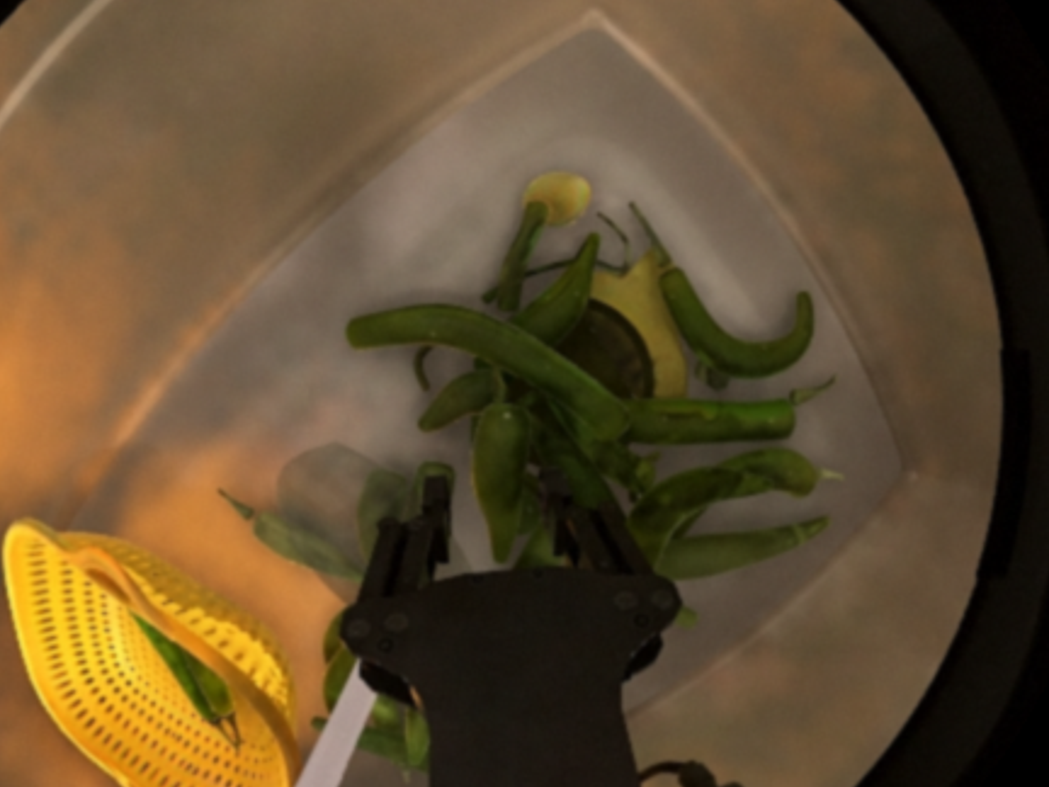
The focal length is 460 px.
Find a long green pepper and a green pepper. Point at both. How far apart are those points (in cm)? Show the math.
Long green pepper: at (423, 316), depth ≈ 18.8 cm
Green pepper: at (496, 504), depth ≈ 17.6 cm
Offset in the image plane ≈ 8.1 cm
Depth offset = 18.8 − 17.6 = 1.2 cm
Distance = √(offset in the image plane² + depth offset²) = √(8.1² + 1.2²) = 8.2 cm
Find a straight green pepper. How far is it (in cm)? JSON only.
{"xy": [683, 414], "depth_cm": 18.9}
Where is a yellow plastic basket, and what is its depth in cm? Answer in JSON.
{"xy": [112, 567], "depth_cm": 15.0}
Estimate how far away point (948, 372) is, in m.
0.130
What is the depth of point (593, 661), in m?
0.089
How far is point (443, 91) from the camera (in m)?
0.190
